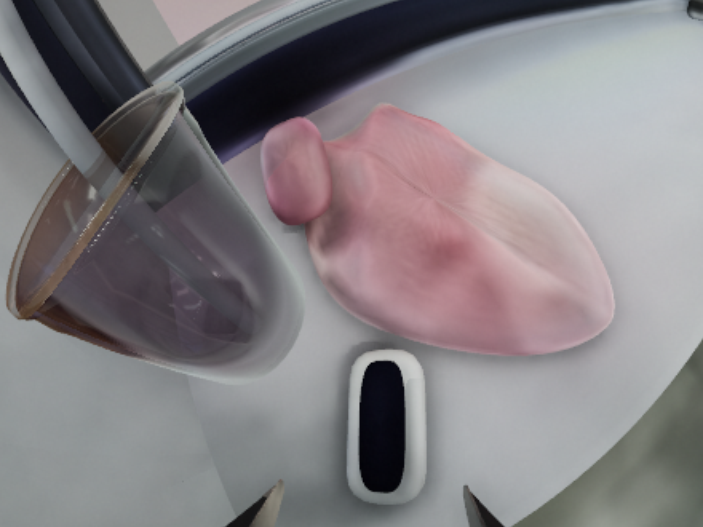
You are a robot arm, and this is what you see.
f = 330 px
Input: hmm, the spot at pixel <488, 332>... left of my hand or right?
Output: Right.
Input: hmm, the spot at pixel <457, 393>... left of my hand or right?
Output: Right.
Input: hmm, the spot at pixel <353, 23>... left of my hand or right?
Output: Left.
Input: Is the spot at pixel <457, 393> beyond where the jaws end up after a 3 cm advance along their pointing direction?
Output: Yes.
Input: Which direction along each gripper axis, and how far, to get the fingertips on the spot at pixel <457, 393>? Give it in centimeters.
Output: Right 3.4 cm, up 1.1 cm, forward 4.6 cm.
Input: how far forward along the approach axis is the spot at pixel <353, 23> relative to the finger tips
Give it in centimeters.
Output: 10.9 cm.
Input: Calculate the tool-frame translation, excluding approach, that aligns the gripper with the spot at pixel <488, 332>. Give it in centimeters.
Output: Right 4.5 cm, up 3.8 cm.
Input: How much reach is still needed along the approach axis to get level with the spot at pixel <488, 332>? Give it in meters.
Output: 0.046 m.
